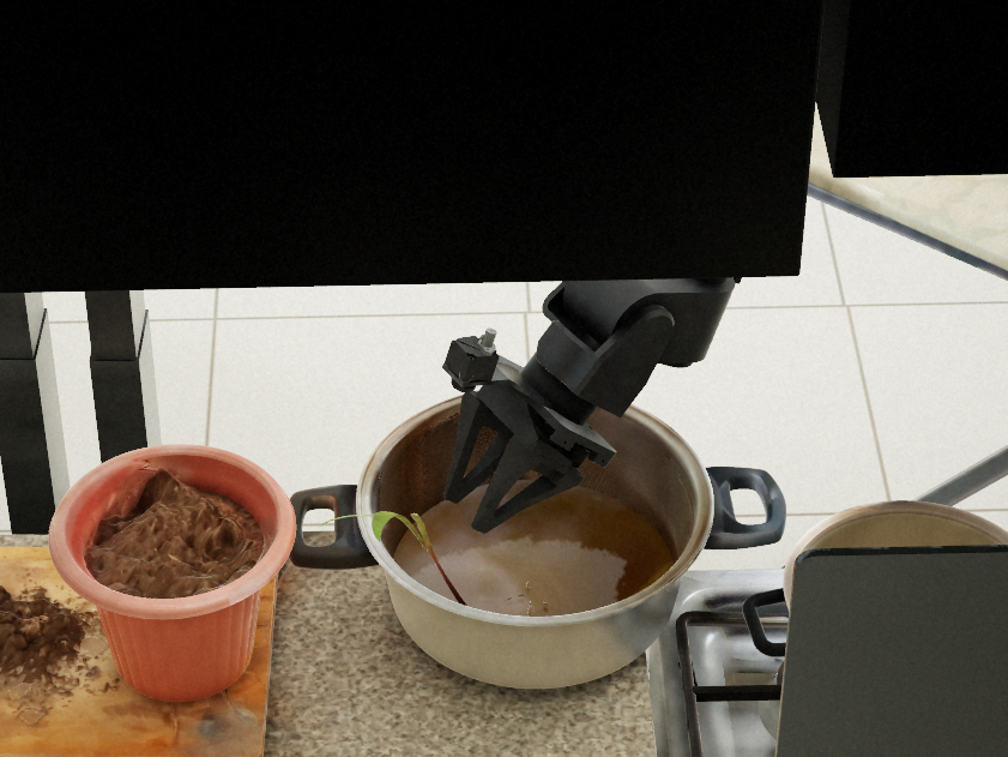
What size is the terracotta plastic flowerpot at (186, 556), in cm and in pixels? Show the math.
Real size ≈ 17.4 cm
Endpoints: (124, 453), (249, 661)
Size in pixels = √((249 - 124)² + (661 - 453)²) = 243 px
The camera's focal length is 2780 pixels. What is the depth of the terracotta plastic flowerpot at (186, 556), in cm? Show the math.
Depth = focal length × real size / size in pixels = 2780 × 17.4 / 243 = 199.1 cm
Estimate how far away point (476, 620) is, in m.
1.939
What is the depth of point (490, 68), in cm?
112.4
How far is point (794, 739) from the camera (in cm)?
141.7
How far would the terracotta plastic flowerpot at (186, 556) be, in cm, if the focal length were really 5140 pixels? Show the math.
Depth = focal length × real size / size in pixels = 5140 × 17.4 / 243 = 368.0 cm
